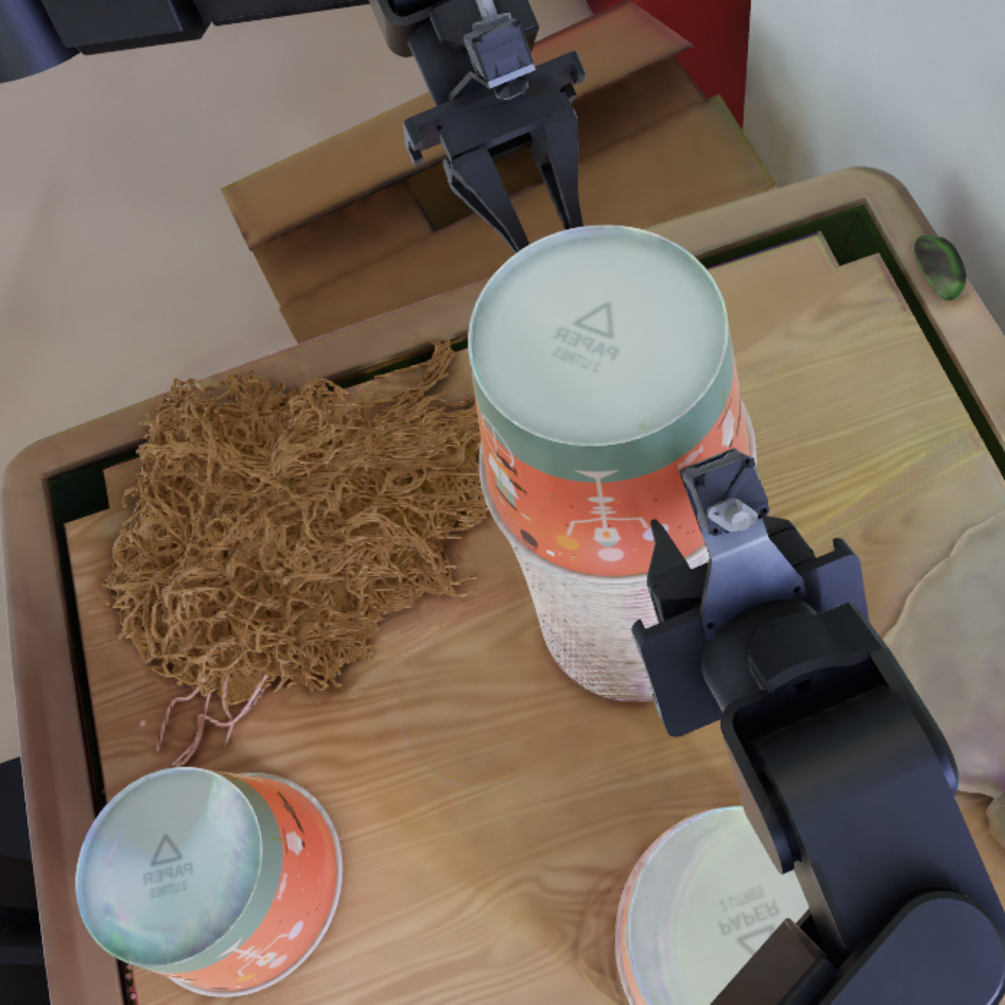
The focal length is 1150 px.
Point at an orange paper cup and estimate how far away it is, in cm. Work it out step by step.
Position in the image: (221, 872)
Endpoints: (76, 871), (340, 892)
Size in pixels = √((340 − 76)² + (892 − 871)²) = 265 px
Physical size ≈ 19.4 cm
Depth = focal length × physical size ÷ size in pixels = 1150 × 19.4 ÷ 265 = 84.2 cm
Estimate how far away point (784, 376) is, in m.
1.058
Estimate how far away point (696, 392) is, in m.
0.554
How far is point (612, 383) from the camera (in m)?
0.560
